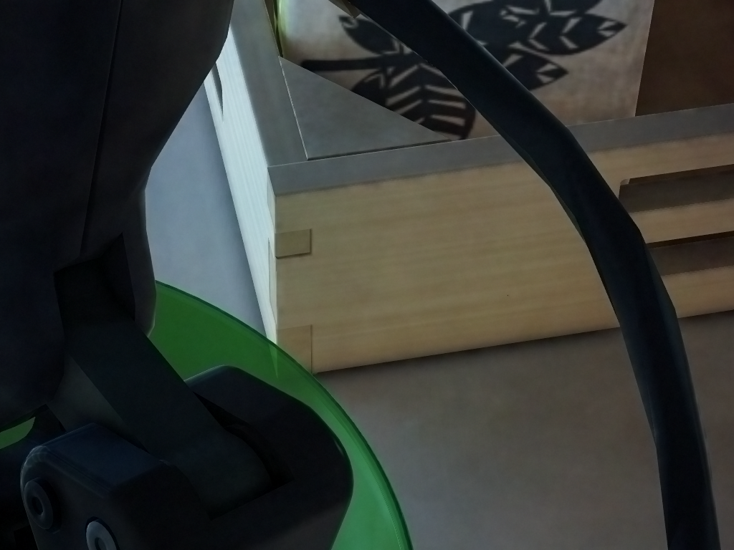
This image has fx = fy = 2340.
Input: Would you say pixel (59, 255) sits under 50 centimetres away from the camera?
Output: yes
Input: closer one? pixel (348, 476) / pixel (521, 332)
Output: pixel (348, 476)
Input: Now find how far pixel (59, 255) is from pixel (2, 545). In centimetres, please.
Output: roughly 4.7 centimetres
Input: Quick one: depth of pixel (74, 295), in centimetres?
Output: roughly 24.9 centimetres
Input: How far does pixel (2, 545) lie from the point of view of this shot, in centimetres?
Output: roughly 27.3 centimetres
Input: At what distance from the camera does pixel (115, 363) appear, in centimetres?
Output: roughly 24.5 centimetres
